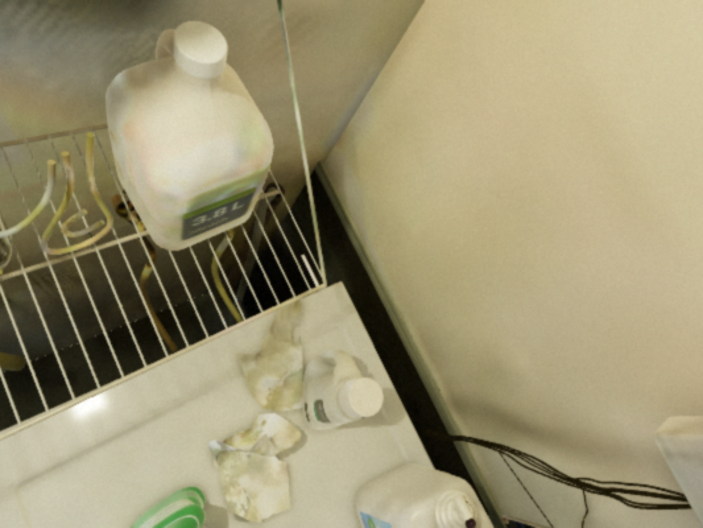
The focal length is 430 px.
A straight line from the surface at [85, 326] to the soiled crumpled paper towel at [242, 475] would be 997 mm long.
Taking depth into account, the white jug at [205, 155] and the surface at [259, 126] are 67 mm apart.
In camera coordinates, the tall white bottle at [329, 383] has a depth of 734 mm.
The image puts the white jug at [205, 155] at a depth of 406 mm.
Between the tall white bottle at [329, 383] and the surface at [400, 524], the distance is 240 mm.
The z-distance from the camera to the soiled crumpled paper towel at [242, 475] is 749 mm.
The camera's distance to the surface at [85, 90] is greater than its distance to the surface at [70, 32] by 78 mm.
